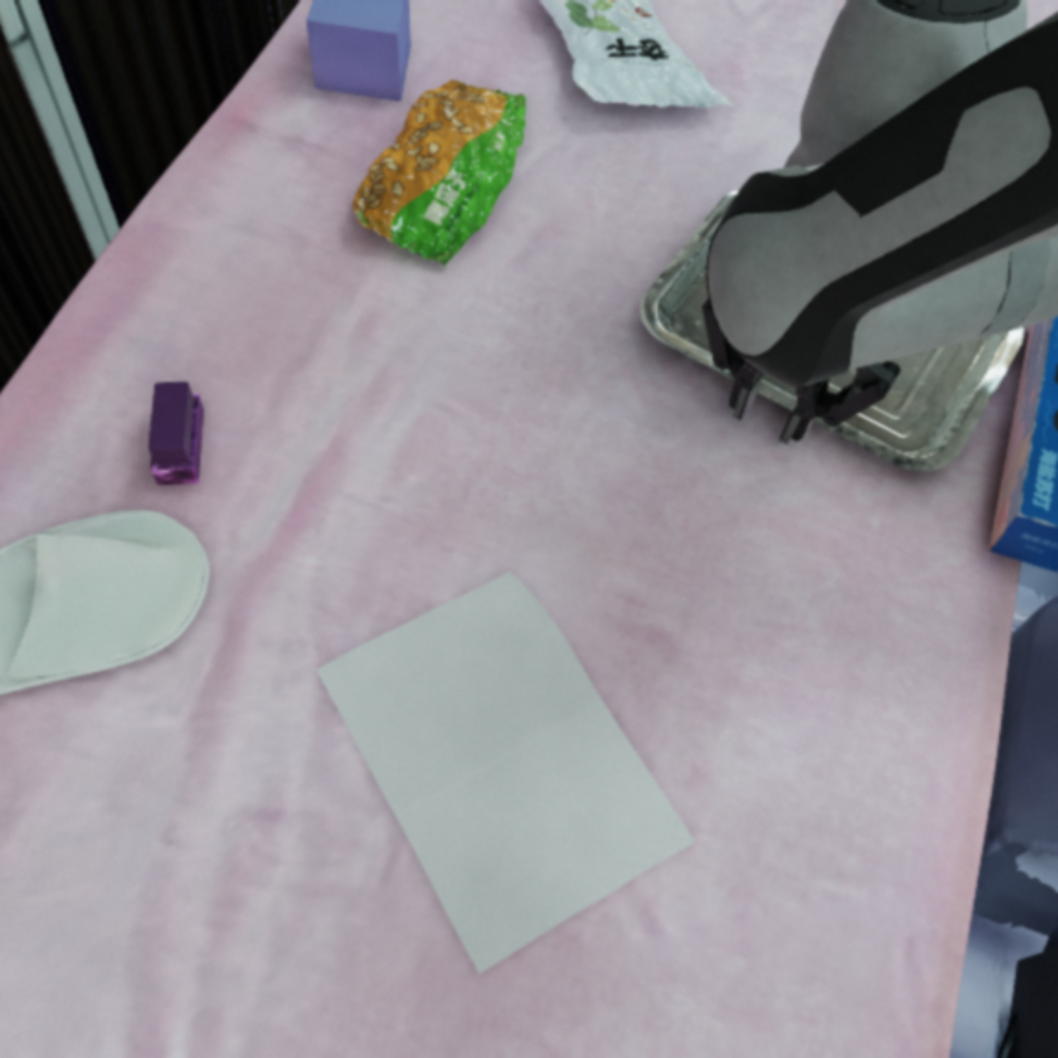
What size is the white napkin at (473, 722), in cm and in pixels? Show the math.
Physical span ~ 20.9 cm
Endpoints: (412, 621), (586, 907)
Span in pixels = sqrt((586 - 412)**2 + (907 - 621)**2) = 335 px
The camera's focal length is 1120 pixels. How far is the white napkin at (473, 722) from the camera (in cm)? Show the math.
Depth = focal length * physical span / span in pixels = 1120 * 20.9 / 335 = 69.9 cm
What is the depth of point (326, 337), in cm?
85.5
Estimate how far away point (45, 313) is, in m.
1.460
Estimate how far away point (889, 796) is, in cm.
68.9
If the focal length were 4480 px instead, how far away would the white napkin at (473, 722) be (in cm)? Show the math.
Depth = focal length * physical span / span in pixels = 4480 * 20.9 / 335 = 279.5 cm
